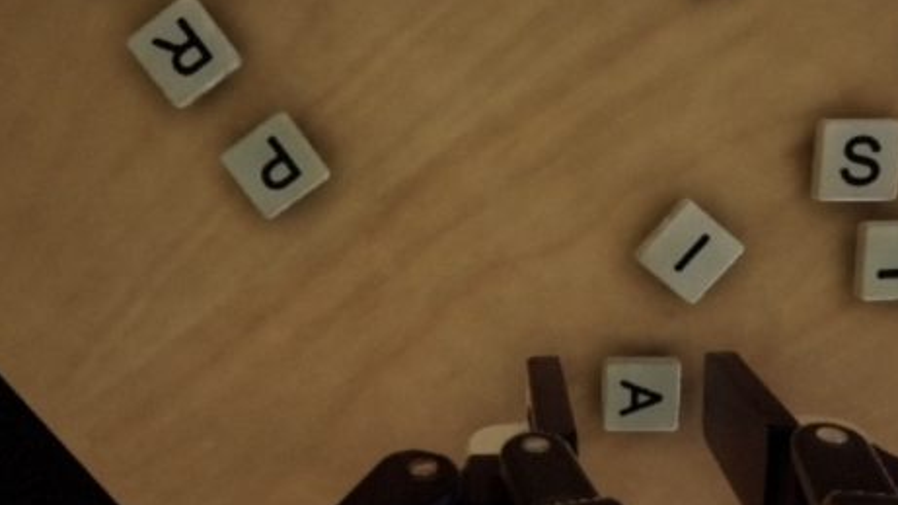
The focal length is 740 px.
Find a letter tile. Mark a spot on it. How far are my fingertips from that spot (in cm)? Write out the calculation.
Where the fingertips would meet: at (630, 390), depth ≈ 16.7 cm
Letter tile: at (639, 394), depth ≈ 18.2 cm
Ahead = object depth - fingertip depth = 18.2 - 16.7 = 1.5 cm
Right of the fingertips ≈ 0.5 cm
Down from the fingertips ≈ 0.4 cm
Total distance = √(ahead² + right² + down²) = √(1.5² + 0.5² + 0.4²) = 1.6 cm
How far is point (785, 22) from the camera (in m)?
0.166
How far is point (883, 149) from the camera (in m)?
0.168
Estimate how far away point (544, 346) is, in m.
0.185
